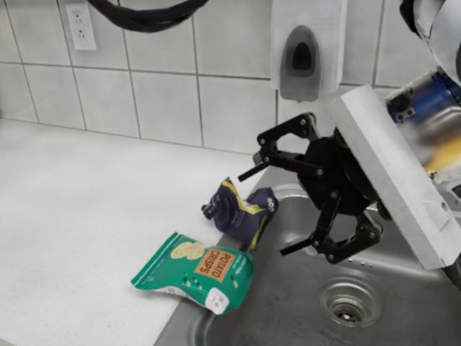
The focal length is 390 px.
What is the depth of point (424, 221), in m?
0.255
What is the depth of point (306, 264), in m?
0.805
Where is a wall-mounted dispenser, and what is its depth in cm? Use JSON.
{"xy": [301, 70], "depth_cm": 72.7}
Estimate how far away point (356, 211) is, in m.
0.366
